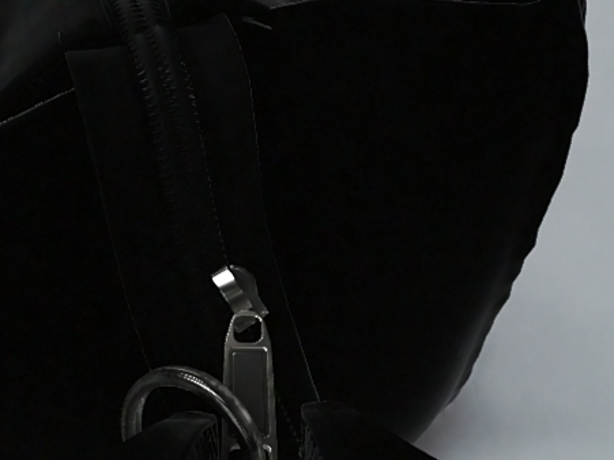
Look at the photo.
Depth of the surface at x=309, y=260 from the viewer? 11.7 cm or so.
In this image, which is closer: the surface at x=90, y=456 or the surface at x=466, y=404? The surface at x=90, y=456 is closer to the camera.
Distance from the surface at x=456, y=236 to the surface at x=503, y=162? Approximately 2.0 cm.
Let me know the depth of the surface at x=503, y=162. Looks like 9.5 cm.
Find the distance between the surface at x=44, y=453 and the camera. It's 10.0 cm away.
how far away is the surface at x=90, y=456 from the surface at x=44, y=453 About 1.2 cm, straight-line.
